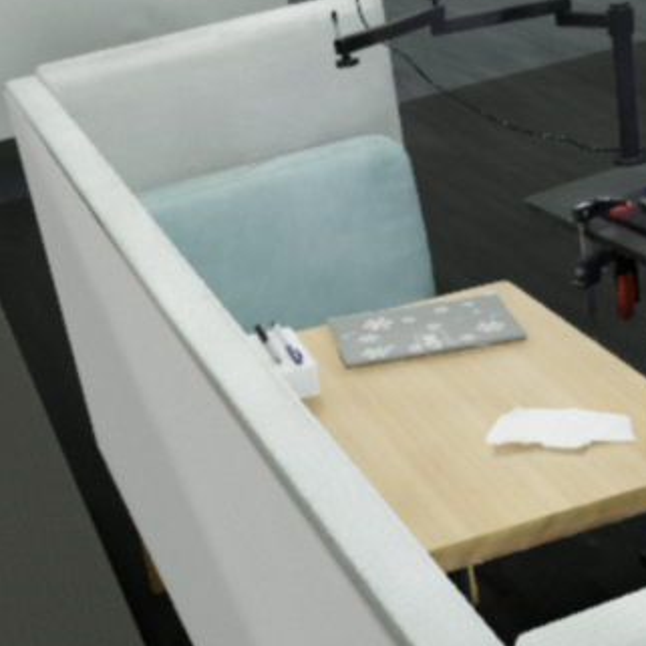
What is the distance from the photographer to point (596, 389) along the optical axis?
194.3cm

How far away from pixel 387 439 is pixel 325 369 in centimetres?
24.0

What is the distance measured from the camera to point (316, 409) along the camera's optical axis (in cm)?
197.7

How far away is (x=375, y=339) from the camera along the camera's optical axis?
2.140 m

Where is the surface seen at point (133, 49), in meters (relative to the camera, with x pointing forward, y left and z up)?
(2.580, 0.334, 0.483)

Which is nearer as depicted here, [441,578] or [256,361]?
[441,578]

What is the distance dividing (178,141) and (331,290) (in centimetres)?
39.3

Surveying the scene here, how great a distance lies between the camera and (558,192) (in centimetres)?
240.6

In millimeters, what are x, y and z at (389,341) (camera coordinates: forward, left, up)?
(2126, -96, -26)

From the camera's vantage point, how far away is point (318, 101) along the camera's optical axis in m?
2.728

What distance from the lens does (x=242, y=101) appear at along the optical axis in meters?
2.677

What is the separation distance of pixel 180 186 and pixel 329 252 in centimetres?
30.2

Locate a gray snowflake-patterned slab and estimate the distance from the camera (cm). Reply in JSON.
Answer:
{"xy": [486, 327], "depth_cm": 213.4}

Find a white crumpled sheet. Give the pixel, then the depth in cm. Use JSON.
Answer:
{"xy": [568, 427], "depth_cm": 183.4}

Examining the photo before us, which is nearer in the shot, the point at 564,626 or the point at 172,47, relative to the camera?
the point at 564,626

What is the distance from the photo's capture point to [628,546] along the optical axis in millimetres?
2901

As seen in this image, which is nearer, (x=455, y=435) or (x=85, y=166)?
(x=455, y=435)

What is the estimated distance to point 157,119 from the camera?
263.5cm

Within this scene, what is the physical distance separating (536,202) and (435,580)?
1.429 metres
